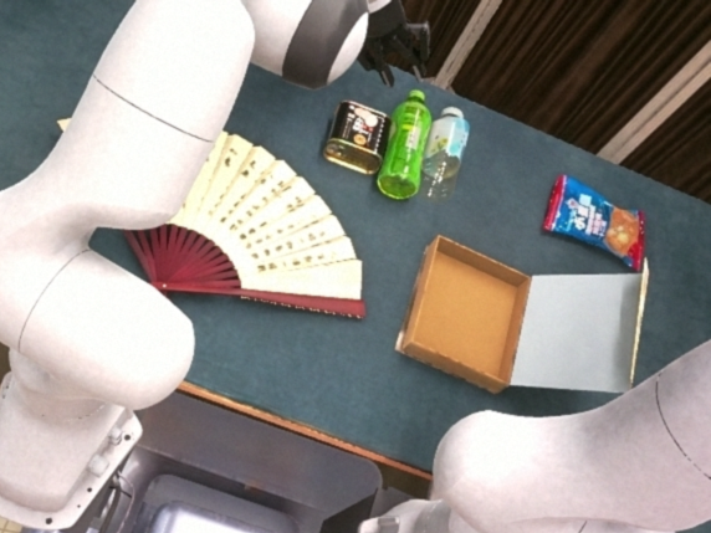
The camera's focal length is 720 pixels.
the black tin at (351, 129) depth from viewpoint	1.178 meters.
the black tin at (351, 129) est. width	0.092 meters.
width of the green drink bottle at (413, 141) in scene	0.060 meters.
